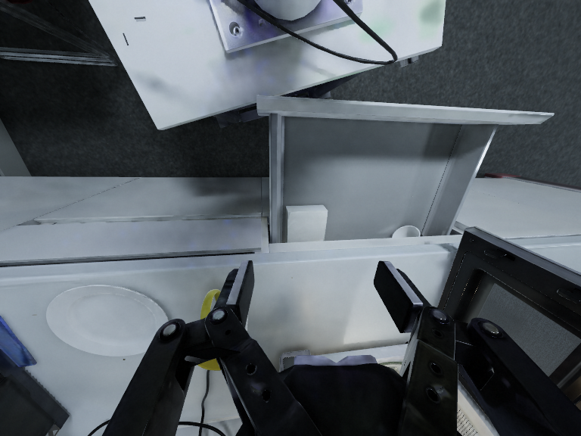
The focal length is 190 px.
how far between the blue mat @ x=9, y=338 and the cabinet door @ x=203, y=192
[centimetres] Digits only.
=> 54.9
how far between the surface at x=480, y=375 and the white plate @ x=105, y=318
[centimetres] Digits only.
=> 52.1
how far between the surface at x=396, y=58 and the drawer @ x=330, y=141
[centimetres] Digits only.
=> 19.2
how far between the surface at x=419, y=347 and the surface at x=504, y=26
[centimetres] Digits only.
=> 182.9
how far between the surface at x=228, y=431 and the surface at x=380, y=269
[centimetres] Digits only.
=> 77.9
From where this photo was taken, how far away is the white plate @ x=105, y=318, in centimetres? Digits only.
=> 35.2
